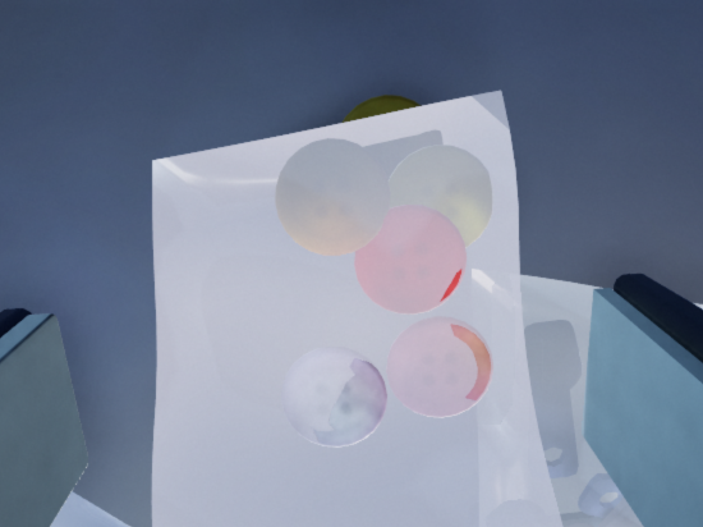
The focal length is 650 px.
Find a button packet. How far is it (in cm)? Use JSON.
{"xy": [309, 404], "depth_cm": 9.3}
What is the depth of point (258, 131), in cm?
9.0
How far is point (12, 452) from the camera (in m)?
0.067
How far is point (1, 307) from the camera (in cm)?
10.0
